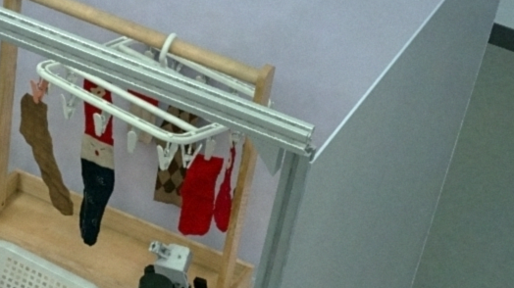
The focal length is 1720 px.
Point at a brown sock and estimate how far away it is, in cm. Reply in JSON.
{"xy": [58, 192], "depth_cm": 318.4}
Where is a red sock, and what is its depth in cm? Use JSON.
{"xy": [203, 180], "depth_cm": 314.5}
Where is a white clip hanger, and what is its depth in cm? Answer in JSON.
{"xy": [115, 111], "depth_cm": 301.4}
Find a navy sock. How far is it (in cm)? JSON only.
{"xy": [93, 196], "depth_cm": 312.6}
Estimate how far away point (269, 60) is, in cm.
329.6
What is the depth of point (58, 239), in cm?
354.4
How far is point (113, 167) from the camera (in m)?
3.08
